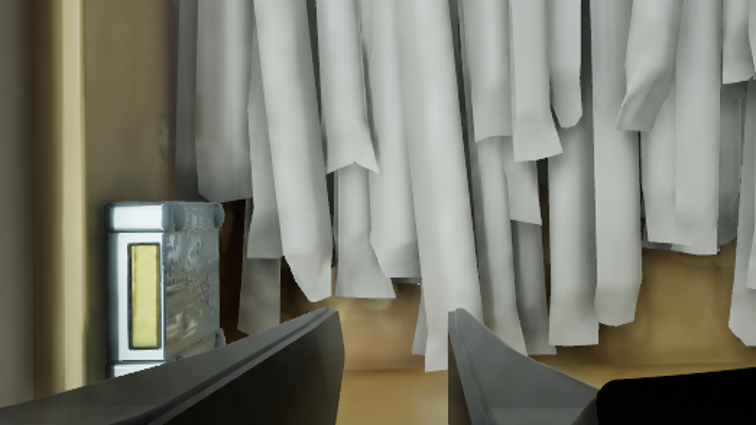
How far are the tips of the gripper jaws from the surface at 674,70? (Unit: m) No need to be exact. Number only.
0.13
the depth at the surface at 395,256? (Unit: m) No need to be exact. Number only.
0.21
